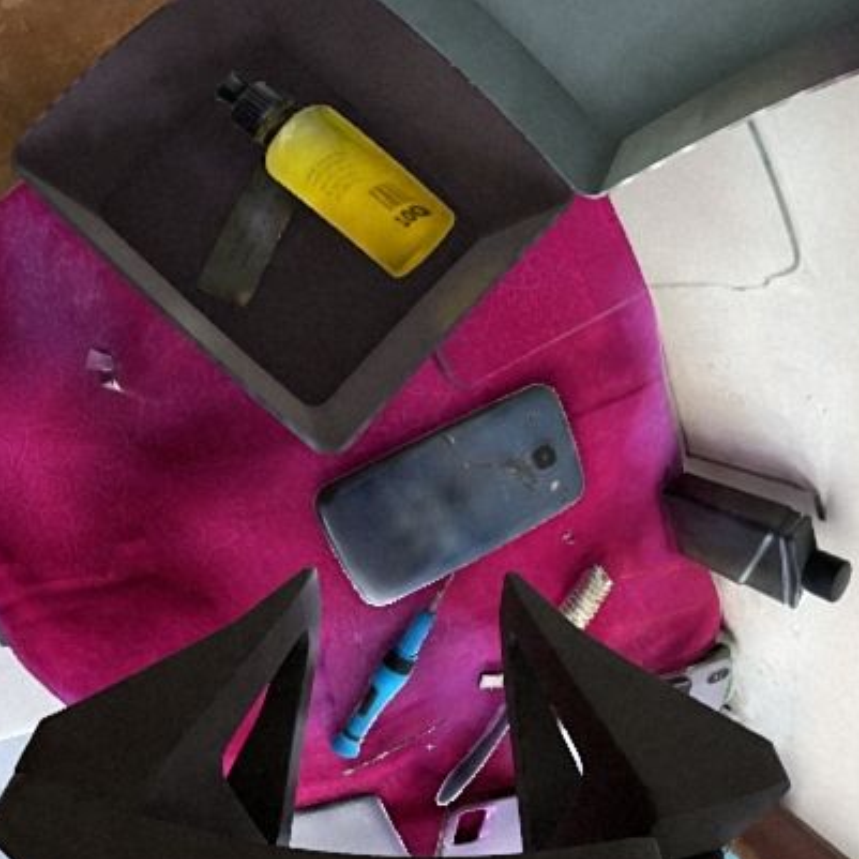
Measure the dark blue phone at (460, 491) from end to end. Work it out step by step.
Actual size ≈ 12.3 cm
Edges: (335, 554), (571, 436)
Size in pixels = √((571 - 335)² + (554 - 436)²) = 264 px
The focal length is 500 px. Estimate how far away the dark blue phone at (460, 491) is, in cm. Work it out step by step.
Distance from the camera = focal length · actual size / size in pixels = 500 · 12.3 / 264 = 23.3 cm
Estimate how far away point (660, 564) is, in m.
0.286
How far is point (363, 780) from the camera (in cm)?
25.5
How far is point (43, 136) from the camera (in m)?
0.099
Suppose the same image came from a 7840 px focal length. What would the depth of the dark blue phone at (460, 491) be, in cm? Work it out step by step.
Distance from the camera = focal length · actual size / size in pixels = 7840 · 12.3 / 264 = 365.3 cm
